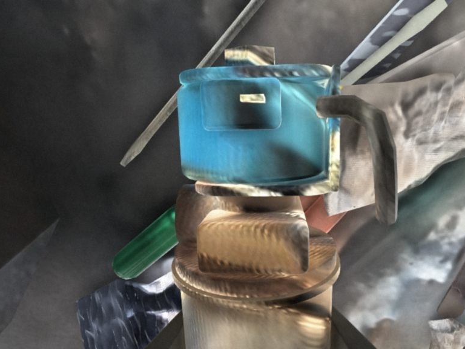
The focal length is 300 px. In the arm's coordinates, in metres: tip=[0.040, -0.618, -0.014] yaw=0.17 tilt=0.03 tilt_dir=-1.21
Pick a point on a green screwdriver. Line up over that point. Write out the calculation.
Green screwdriver: at (145, 252)
Going straight down, the gripper lands at: (257, 299)
Offset right in the picture ≈ -0.070 m
Offset up in the picture ≈ -0.029 m (measured in the arm's xy plane; from this camera angle, the point appears above the landing spot)
Picture right, in the arm's axes = (cos(yaw), sin(yaw)) = (cos(0.17), sin(0.17)) = (0.986, 0.169)
Picture up, in the arm's axes = (-sin(yaw), cos(yaw)) = (-0.169, 0.986)
Move = offset right · picture right + offset up · picture up = -0.070 · (0.986, 0.169) + (-0.029) · (-0.169, 0.986) = (-0.064, -0.040) m
New position = tip + move = (0.040, -0.618) + (-0.064, -0.040) = (-0.024, -0.658) m
Length of the move = √((-0.064)² + (-0.040)²) = 0.075 m
Lined up already (within 0.02 m)? 0.075 ≥ 0.02, so no
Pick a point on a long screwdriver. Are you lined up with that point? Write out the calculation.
Long screwdriver: at (217, 48)
Going straight down, the gripper lands at: (257, 299)
Offset right in the picture ≈ -0.016 m
Offset up in the picture ≈ 0.088 m
Picture right, in the arm's axes = (cos(yaw), sin(yaw)) = (cos(0.17), sin(0.17)) = (0.986, 0.169)
Picture up, in the arm's axes = (-sin(yaw), cos(yaw)) = (-0.169, 0.986)
Move = offset right · picture right + offset up · picture up = -0.016 · (0.986, 0.169) + 0.088 · (-0.169, 0.986) = (-0.031, 0.084) m
New position = tip + move = (0.040, -0.618) + (-0.031, 0.084) = (0.009, -0.534) m
Length of the move = √((-0.031)² + 0.084²) = 0.090 m
Lined up (within 0.02 m)? 0.090 ≥ 0.02, so no
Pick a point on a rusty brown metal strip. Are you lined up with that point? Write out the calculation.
Rusty brown metal strip: at (454, 302)
Going straight down, the gripper lands at: (257, 299)
Offset right in the picture ≈ 0.153 m
Offset up in the picture ≈ -0.099 m
Picture right, in the arm's axes = (cos(yaw), sin(yaw)) = (cos(0.17), sin(0.17)) = (0.986, 0.169)
Picture up, in the arm's axes = (-sin(yaw), cos(yaw)) = (-0.169, 0.986)
Move = offset right · picture right + offset up · picture up = 0.153 · (0.986, 0.169) + (-0.099) · (-0.169, 0.986) = (0.168, -0.072) m
New position = tip + move = (0.040, -0.618) + (0.168, -0.072) = (0.208, -0.690) m
Length of the move = √(0.168² + (-0.072)²) = 0.183 m
Lined up (within 0.02 m)? 0.183 ≥ 0.02, so no
